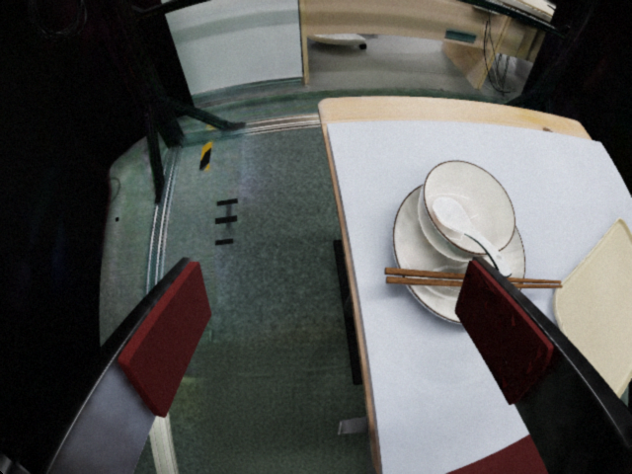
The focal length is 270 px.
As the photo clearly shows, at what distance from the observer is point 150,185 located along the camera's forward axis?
111.5 cm

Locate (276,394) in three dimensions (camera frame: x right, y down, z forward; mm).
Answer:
(-129, 506, 763)

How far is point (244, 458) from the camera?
2.173 ft

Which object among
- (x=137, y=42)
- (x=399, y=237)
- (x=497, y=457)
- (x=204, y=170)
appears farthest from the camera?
(x=204, y=170)

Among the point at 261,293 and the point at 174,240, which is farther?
the point at 174,240

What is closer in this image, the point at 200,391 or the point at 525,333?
the point at 525,333

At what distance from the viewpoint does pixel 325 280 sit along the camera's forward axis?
3.023 ft

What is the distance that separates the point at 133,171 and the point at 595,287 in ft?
5.65

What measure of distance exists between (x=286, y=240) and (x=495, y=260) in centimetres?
81.9

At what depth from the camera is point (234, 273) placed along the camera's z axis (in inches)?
36.86

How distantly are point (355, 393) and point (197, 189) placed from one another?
101.3 cm

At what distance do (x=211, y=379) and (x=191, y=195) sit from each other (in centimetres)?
75.3

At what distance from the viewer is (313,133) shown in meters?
1.21

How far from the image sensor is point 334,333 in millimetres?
847

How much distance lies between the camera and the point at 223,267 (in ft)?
3.10

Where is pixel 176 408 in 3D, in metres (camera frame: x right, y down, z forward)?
(-0.489, 0.599, 0.727)

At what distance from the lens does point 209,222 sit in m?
1.02

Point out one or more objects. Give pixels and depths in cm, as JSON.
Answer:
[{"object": "white soup spoon", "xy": [459, 220], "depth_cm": 29.3}, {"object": "brown wooden chopstick", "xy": [424, 281], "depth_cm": 25.6}]
